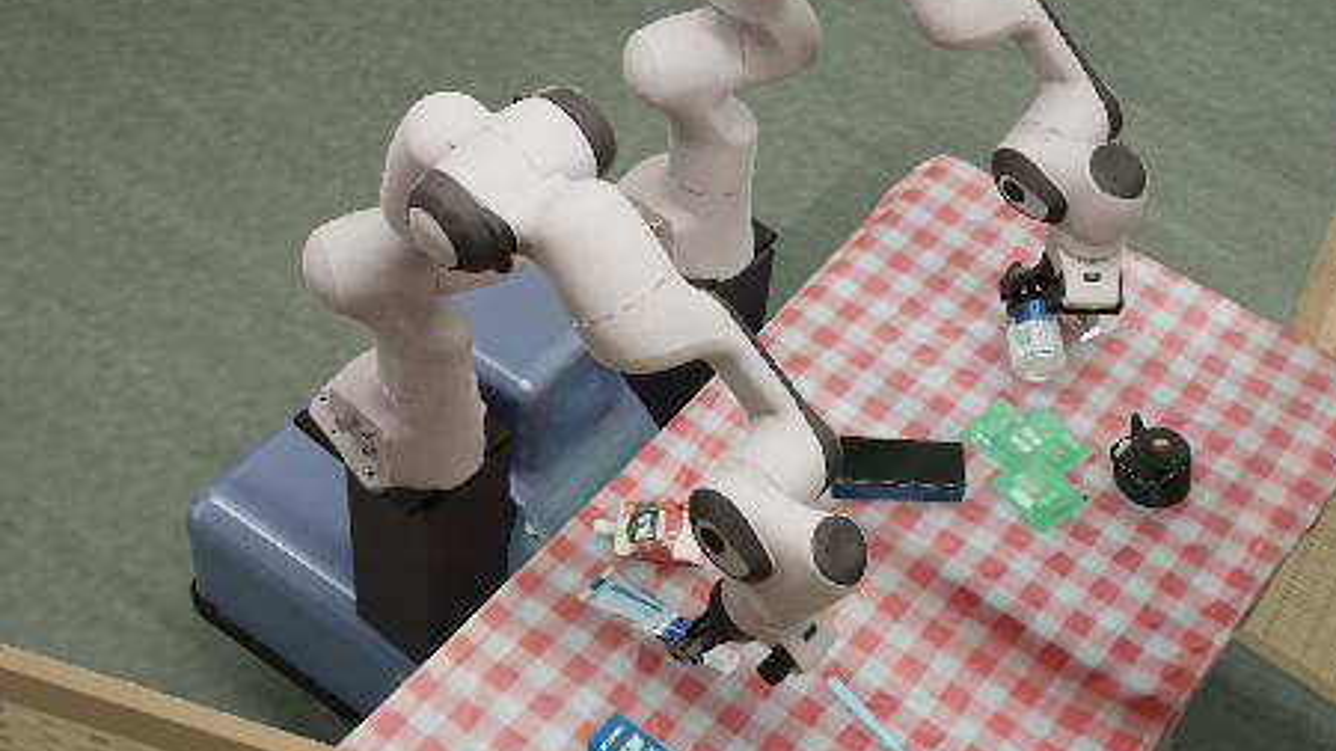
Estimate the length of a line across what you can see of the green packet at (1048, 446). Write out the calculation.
Physical size ≈ 9.1 cm
Opposite edges: (1018, 422), (1074, 467)
Size in pixels = sqrt((1074 - 1018)^2 + (467 - 422)^2) = 72 px
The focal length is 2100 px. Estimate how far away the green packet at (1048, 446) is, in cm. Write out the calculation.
Depth = focal length * physical size / size in pixels = 2100 * 9.1 / 72 = 265.4 cm
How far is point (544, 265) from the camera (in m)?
1.938
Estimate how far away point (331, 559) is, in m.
2.843
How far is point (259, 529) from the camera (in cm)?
286.6
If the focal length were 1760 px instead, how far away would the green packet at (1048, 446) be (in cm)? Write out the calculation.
Depth = focal length * physical size / size in pixels = 1760 * 9.1 / 72 = 222.4 cm
